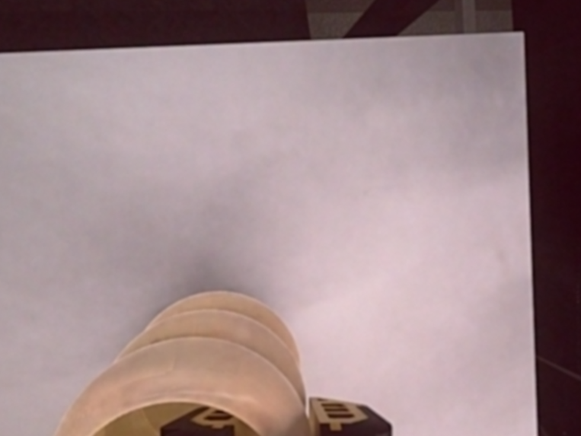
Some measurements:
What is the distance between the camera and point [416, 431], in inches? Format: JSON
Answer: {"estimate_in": 12.4}
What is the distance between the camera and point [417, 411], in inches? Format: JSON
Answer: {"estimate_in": 12.4}
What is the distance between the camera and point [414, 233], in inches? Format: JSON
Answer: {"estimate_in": 11.6}
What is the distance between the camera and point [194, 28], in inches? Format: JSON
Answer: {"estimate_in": 15.7}
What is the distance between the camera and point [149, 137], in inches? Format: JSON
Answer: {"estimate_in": 9.0}
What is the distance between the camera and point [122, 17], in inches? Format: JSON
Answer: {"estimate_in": 14.9}
